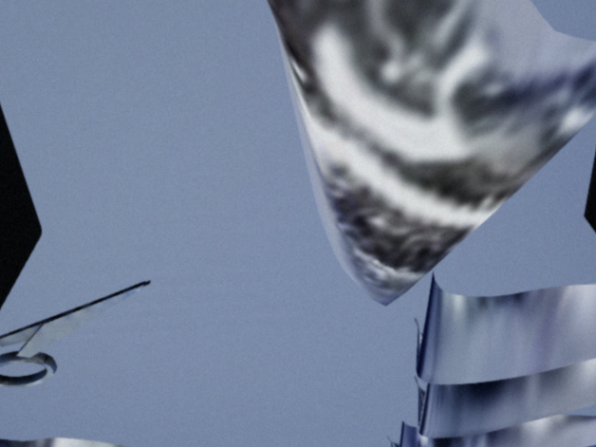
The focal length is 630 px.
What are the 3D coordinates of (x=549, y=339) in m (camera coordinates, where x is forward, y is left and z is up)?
(0.202, -0.080, -0.037)

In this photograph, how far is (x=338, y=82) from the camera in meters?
0.10

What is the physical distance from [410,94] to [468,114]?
0.01 meters

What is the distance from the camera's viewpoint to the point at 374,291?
5.72 inches

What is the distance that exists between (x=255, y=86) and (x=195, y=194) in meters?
0.04

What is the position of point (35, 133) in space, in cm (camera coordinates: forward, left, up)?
(13.2, 5.6, 1.9)

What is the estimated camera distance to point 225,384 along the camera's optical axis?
24.9cm

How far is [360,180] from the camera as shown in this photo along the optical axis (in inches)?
4.59

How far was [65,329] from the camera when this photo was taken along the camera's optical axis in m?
0.20

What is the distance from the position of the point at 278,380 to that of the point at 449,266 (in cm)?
9.4

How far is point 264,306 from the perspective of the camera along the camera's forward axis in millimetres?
200

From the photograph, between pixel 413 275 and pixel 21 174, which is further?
pixel 413 275

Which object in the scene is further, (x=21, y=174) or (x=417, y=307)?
(x=417, y=307)

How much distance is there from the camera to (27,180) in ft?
0.47

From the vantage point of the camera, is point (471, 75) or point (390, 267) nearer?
point (471, 75)

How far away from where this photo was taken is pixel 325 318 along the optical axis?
0.21m

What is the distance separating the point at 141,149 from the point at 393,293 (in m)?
0.07
